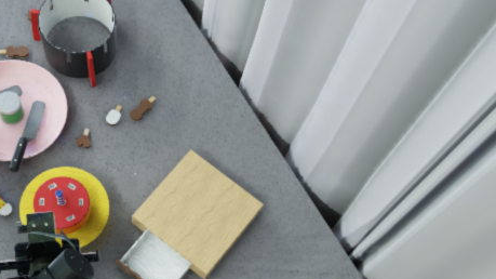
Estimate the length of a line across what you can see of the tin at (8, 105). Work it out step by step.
Real size: about 7.4 cm
Opposite edges: (4, 92), (16, 125)
Apparent size = sqrt((16 - 4)^2 + (125 - 92)^2) = 35 px
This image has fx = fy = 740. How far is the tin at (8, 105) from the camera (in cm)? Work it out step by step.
Depth = focal length * real size / apparent size = 740 * 7.4 / 35 = 156.5 cm
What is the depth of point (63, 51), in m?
1.470
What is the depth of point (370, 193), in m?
1.385
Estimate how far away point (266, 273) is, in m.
1.466
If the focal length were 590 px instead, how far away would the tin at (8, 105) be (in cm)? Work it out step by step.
Depth = focal length * real size / apparent size = 590 * 7.4 / 35 = 124.7 cm
